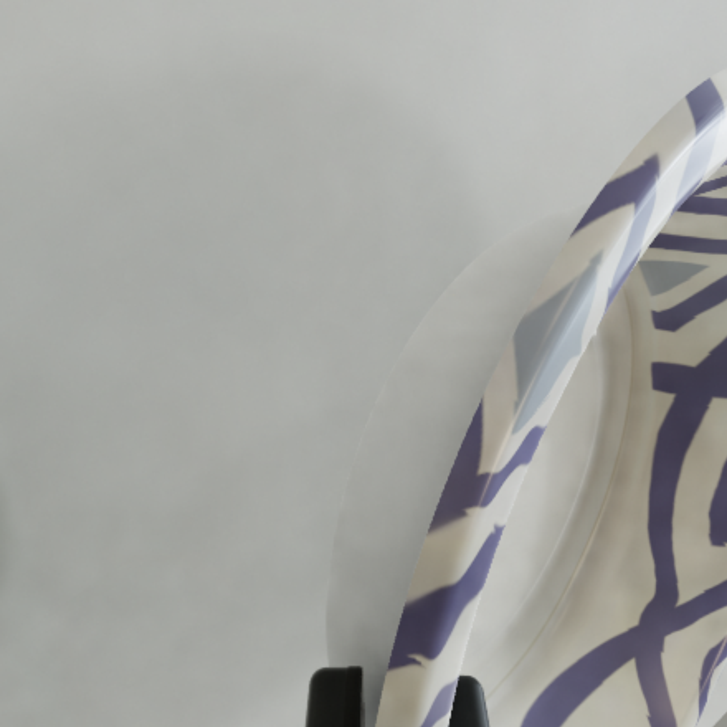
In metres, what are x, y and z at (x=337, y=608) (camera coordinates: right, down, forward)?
(-0.003, 0.034, 0.121)

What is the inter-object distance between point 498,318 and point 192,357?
0.09m

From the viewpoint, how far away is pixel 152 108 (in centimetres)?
16.4

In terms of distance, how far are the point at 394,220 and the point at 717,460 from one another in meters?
0.09

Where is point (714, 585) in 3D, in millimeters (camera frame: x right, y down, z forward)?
(79, 50, 195)

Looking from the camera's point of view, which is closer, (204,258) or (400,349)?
(204,258)

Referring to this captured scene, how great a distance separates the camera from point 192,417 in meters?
0.19

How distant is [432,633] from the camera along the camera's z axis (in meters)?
0.09

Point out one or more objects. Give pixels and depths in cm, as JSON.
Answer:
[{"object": "patterned bowl", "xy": [585, 560], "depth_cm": 19.9}]

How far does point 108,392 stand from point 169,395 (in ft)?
0.04

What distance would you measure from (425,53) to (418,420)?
0.380ft

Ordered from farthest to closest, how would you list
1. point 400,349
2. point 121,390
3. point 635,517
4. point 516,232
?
point 400,349 > point 635,517 > point 121,390 > point 516,232

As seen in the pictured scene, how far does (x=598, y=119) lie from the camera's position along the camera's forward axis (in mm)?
246

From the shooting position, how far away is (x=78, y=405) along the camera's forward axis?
0.17 metres

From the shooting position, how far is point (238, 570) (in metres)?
0.22

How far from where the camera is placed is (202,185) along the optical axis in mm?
176

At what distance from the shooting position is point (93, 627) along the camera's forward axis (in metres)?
0.19

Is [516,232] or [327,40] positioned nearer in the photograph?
[516,232]
